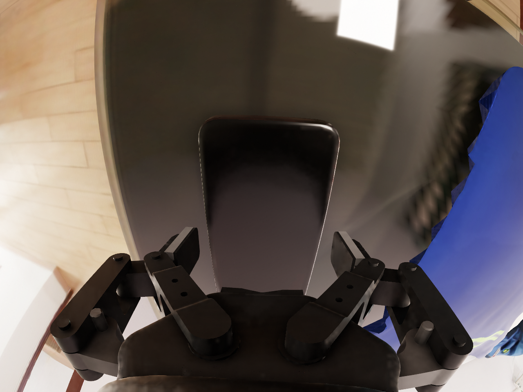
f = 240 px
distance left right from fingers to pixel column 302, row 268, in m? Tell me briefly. Approximately 0.028 meters right.
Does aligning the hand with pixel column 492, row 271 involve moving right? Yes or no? Yes
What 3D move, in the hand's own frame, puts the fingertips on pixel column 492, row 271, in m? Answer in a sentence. The gripper should go 0.291 meters right, 0.074 meters down and 0.028 meters forward.
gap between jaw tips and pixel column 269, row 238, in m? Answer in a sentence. I'd put it at 0.007 meters.
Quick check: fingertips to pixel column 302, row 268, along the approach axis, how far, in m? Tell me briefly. Roughly 0.015 meters ahead of the tips.
